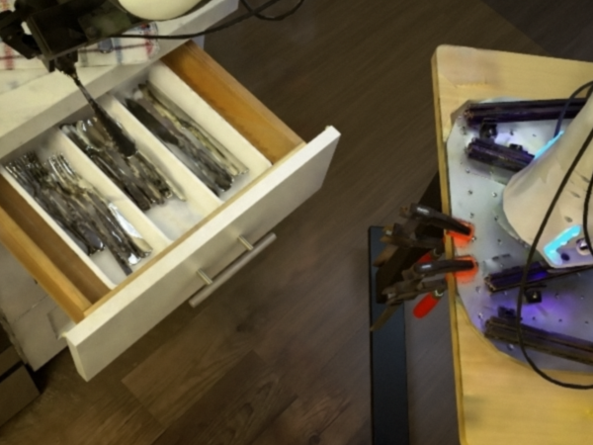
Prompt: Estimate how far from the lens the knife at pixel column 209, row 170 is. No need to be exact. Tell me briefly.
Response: 4 ft or so.

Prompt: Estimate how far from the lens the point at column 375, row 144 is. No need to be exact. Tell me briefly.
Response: 7 ft or so.

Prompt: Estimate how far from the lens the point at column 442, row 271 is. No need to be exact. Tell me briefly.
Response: 3 ft or so.

